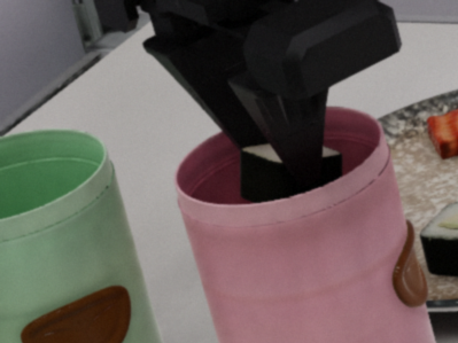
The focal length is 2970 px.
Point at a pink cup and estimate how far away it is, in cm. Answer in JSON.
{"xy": [289, 278], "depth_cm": 139.7}
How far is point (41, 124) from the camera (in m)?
1.938
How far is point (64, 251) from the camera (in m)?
1.444
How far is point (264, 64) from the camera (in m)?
1.319
